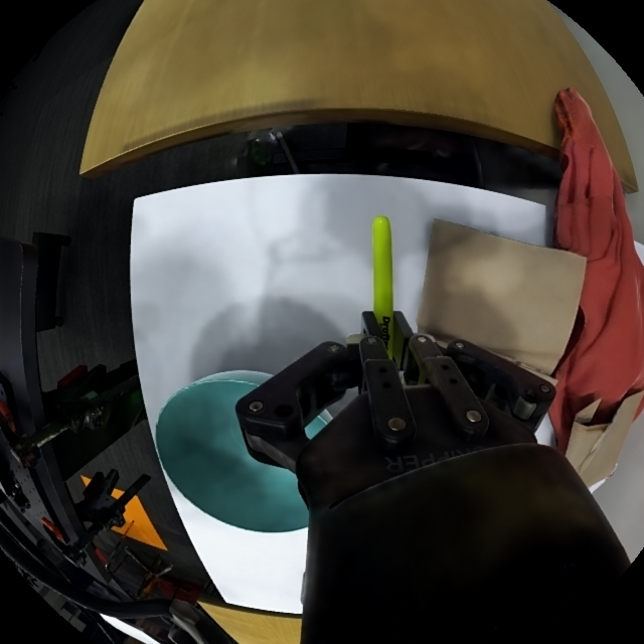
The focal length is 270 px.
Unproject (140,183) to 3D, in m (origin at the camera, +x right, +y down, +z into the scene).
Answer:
(-0.810, -0.617, 0.907)

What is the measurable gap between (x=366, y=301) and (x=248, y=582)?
1.696 ft

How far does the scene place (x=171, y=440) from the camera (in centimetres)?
21.1

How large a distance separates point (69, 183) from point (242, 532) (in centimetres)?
180.5

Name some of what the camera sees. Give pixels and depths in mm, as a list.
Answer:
- brown paper [590,454]: 181 mm

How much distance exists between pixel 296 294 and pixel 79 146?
1.810m

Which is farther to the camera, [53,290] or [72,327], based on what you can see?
[72,327]

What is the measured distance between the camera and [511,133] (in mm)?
206

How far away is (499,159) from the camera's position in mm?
640

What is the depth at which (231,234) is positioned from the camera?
0.754 ft

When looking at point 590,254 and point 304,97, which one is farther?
point 304,97

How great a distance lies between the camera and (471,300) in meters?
0.220

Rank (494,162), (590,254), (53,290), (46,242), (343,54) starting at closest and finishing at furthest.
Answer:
(590,254) < (343,54) < (494,162) < (46,242) < (53,290)

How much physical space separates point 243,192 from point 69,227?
152.1 centimetres

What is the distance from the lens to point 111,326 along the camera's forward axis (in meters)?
1.006

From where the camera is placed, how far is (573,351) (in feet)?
0.618

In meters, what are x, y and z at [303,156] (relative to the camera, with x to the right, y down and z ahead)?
(-0.067, -0.591, 0.842)

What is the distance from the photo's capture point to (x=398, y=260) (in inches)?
8.97
